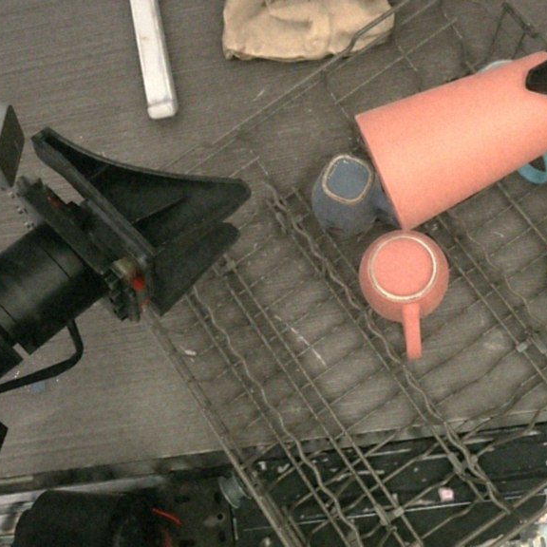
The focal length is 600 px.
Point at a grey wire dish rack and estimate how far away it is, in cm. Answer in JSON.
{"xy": [243, 482], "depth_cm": 51.3}
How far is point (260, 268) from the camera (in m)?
0.633
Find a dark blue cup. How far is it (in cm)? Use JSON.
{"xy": [348, 209], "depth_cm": 54.3}
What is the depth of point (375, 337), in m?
0.598
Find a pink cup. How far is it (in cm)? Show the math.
Position in the image: (470, 129)
Edge pixels: (453, 81), (495, 181)
Span in the image = √((495 - 453)² + (181 - 81)²) = 108 px
Physical span ≈ 7.1 cm
Depth = focal length · physical span / span in the image = 600 · 7.1 / 108 = 39.4 cm
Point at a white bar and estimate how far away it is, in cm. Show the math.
Position in the image: (152, 43)
Edge pixels: (140, 63), (168, 58)
Span in the image = √((168 - 140)² + (63 - 58)²) = 28 px
Physical span ≈ 3.2 cm
Depth = focal length · physical span / span in the image = 600 · 3.2 / 28 = 68.6 cm
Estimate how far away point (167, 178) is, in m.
0.354
